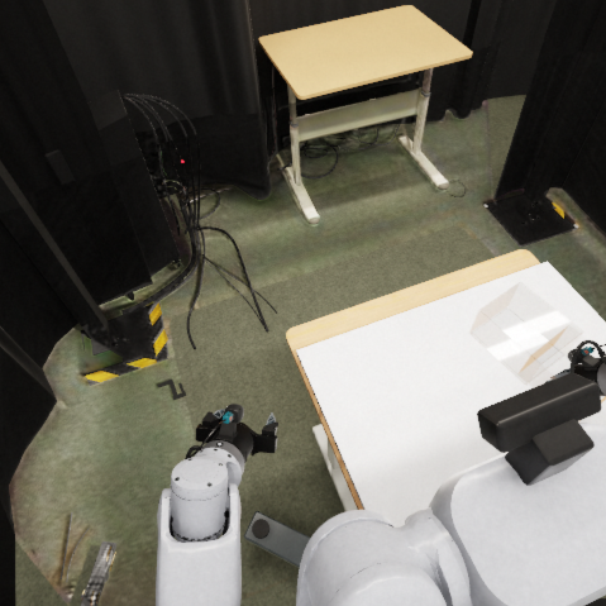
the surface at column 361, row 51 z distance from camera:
7.1 feet
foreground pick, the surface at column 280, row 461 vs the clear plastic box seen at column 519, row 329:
the clear plastic box seen at column 519, row 329
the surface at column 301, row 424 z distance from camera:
6.1 feet
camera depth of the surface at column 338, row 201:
8.6 feet
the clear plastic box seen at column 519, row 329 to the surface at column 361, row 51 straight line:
5.3 feet
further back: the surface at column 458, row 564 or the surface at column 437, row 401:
the surface at column 437, row 401
